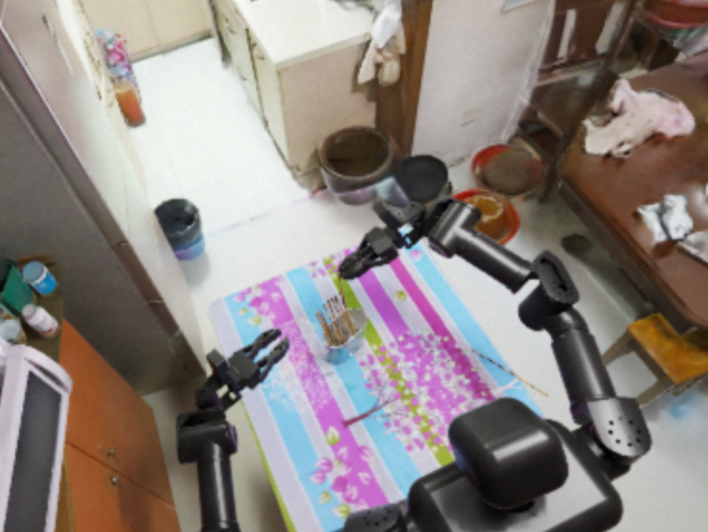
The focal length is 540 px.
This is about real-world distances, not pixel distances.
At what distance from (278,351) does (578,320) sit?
25.82 inches

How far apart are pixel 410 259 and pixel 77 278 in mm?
1068

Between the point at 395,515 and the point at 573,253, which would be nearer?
the point at 395,515

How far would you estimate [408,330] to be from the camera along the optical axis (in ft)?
5.648

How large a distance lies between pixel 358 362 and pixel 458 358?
29.4cm

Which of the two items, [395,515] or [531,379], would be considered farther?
[531,379]

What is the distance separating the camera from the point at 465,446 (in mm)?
922

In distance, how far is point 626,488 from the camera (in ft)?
7.166

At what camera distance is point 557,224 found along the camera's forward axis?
282.3 centimetres

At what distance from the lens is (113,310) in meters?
1.670

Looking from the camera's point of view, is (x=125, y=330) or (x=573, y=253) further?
(x=573, y=253)

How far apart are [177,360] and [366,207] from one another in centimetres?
129.3

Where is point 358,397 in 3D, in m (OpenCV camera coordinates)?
(0.002, 0.382, 1.605)

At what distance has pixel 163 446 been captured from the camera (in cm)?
217.8

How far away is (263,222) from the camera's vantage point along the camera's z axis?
9.210 ft

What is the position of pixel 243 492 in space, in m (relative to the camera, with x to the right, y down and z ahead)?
(-0.447, 0.896, 2.102)

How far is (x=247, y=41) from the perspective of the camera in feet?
8.564
